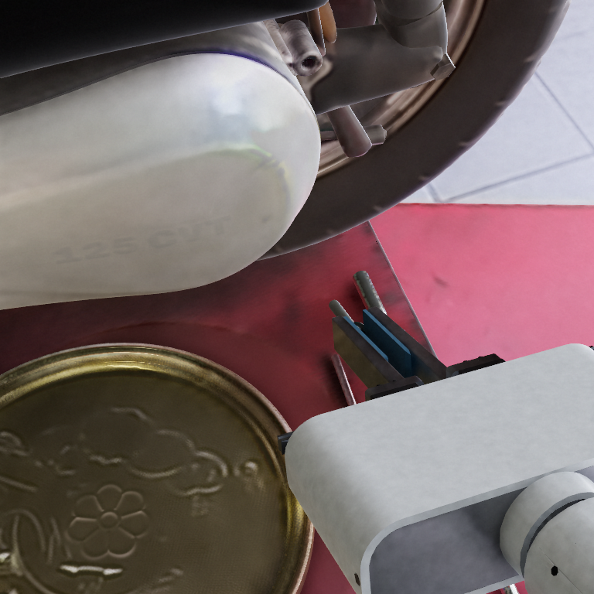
Input: Find the distance between the surface at x=417, y=209 and the camera. (in inches) No need to be exact.
Output: Around 45 inches
Input: Is the camera closer to the surface at x=472, y=288 than to the surface at x=311, y=39? Write 1 for yes and 0 for no.
Output: 0
Input: Please report the distance between the lens and the surface at x=540, y=270. (in inches) No need to be exact.
Output: Around 45 inches
Input: quick q: the surface at x=168, y=407 farther from cam than the surface at x=560, y=270? Write 1 for yes and 0 for no.
Output: 0
Input: What's the range from the camera to the surface at x=168, y=123 (inches)? No need to be exact.
Output: Around 20 inches
Input: How long would a straight line from the surface at x=168, y=407 to the surface at x=168, y=123 be (inches)? No need to be exact.
Output: Around 13 inches
